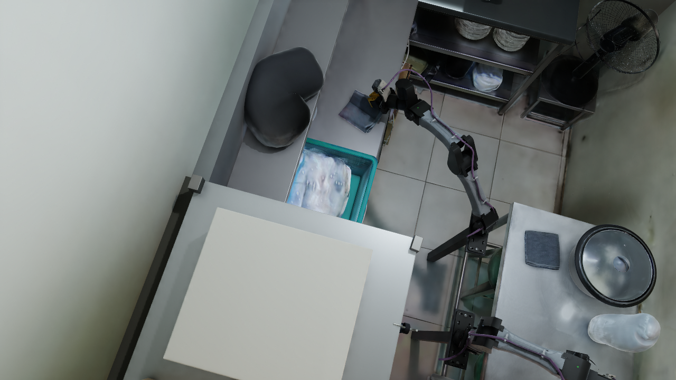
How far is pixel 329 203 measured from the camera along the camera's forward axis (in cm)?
171.4

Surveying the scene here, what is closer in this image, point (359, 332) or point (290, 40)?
point (359, 332)

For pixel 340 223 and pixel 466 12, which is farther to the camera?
pixel 466 12

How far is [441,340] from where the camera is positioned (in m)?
1.910

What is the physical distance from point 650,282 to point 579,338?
333mm

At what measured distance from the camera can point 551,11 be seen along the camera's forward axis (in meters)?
2.155

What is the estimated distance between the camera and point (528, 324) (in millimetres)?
1775

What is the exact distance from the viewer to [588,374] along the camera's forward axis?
3.999 ft

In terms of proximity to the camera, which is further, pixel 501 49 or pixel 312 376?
pixel 501 49

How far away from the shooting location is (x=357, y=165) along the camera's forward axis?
5.873ft

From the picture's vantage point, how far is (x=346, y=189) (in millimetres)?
1742

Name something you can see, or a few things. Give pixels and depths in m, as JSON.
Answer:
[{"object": "round cookware", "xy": [612, 273], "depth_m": 1.706}, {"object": "folded cloth", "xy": [355, 114], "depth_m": 1.927}, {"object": "blue-grey cloth", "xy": [539, 246], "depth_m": 1.859}, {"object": "flat carton", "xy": [250, 317], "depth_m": 0.930}]

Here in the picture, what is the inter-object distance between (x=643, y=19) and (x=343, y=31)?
141.7 centimetres

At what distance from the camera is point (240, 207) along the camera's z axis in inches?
44.20

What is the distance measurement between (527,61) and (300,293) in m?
2.081

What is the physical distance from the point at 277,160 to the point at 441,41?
1416 millimetres

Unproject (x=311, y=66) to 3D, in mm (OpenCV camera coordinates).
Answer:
(-87, -404, 1497)

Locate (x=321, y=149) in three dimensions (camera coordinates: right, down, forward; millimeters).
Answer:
(-61, -156, 1745)
